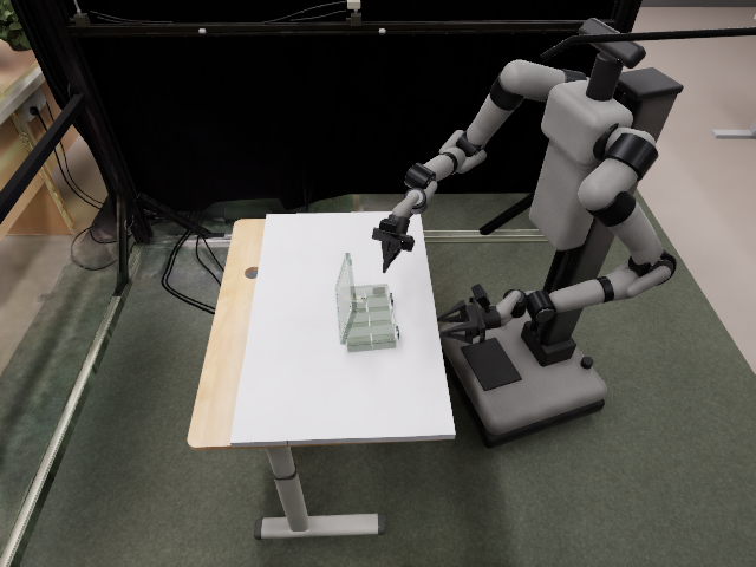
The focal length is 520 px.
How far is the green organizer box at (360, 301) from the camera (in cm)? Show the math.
Actual span ≈ 15.3 cm
Edge pixels: (336, 304), (393, 298)
Apparent span = √((393 − 336)² + (304 − 298)²) = 57 px
Depth = focal length × actual span ÷ apparent span = 520 × 15.3 ÷ 57 = 139.6 cm
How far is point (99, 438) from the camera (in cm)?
188.8
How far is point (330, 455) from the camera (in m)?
1.856
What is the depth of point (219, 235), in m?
2.594
